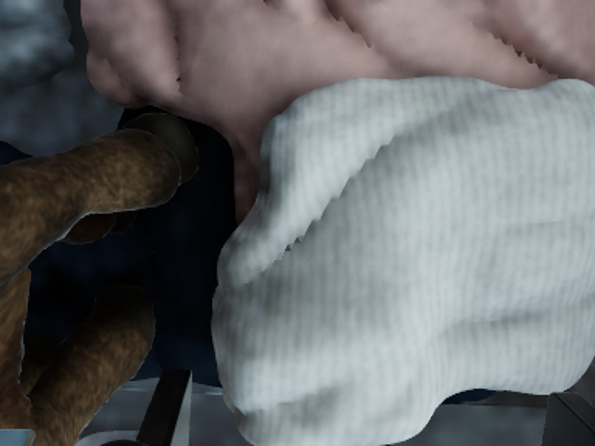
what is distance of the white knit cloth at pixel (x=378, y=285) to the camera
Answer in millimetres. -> 207
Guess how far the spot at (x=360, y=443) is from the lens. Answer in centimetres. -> 20.4
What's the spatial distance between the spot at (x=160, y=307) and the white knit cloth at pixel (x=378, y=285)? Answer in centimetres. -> 11.7
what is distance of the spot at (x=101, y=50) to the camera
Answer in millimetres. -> 243
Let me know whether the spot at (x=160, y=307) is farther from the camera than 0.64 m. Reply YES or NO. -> NO
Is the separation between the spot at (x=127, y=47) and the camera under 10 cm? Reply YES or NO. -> NO
